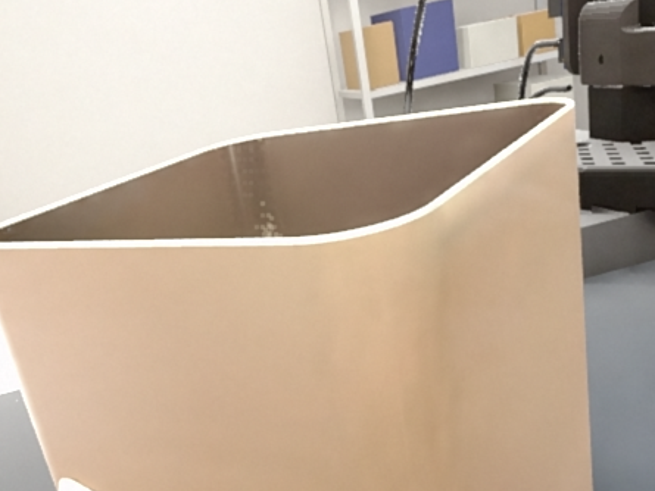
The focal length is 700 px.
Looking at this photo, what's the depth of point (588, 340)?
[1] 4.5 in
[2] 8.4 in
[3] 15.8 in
2
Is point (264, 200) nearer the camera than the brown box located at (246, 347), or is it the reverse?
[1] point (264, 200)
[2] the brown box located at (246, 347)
2
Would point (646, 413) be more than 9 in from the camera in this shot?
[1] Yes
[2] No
2
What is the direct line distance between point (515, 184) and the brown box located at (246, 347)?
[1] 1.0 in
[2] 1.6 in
2
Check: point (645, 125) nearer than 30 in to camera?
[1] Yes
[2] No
1
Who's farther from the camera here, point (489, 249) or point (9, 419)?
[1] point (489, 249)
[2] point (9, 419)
2
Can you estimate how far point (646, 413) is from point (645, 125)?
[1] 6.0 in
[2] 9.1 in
1
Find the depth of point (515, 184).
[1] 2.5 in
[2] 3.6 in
2
